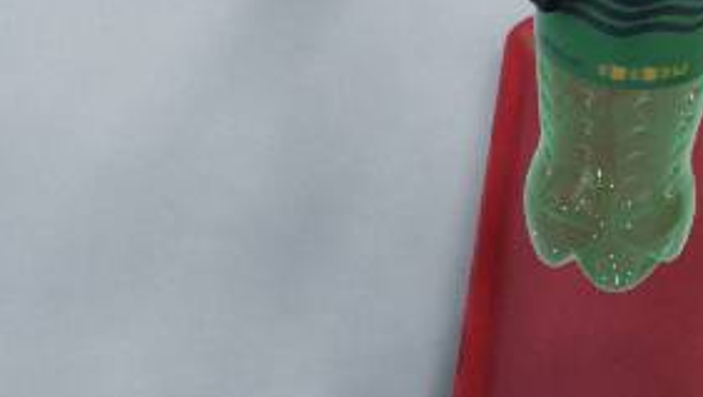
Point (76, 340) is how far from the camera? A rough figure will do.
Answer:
45 cm.
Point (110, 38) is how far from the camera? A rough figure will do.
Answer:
61 cm.
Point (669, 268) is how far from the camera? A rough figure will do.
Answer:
46 cm.
